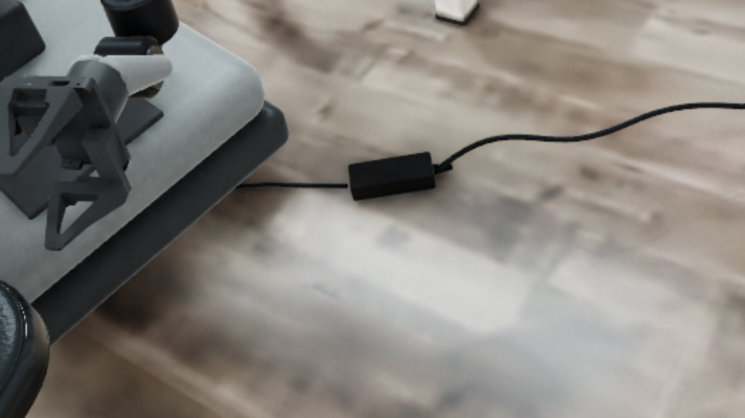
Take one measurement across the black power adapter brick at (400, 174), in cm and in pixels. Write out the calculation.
Physical span ≈ 13.8 cm
Endpoints: (349, 183), (452, 166)
Apparent span = sqrt((452 - 349)^2 + (183 - 166)^2) = 104 px
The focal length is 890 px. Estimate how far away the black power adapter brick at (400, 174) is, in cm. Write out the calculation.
Distance = focal length * physical span / apparent span = 890 * 13.8 / 104 = 118.1 cm
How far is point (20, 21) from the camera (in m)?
1.158
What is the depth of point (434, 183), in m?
1.161
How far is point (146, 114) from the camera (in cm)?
106.9
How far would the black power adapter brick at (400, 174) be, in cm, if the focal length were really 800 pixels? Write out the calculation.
Distance = focal length * physical span / apparent span = 800 * 13.8 / 104 = 106.2 cm
